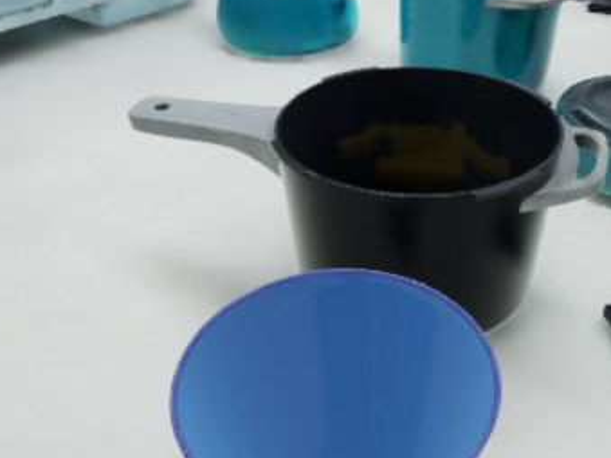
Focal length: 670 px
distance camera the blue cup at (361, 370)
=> 206 mm.
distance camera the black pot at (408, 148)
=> 331 mm.
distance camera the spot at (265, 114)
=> 293 mm.
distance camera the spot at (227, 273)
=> 323 mm.
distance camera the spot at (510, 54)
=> 422 mm.
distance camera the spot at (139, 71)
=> 540 mm.
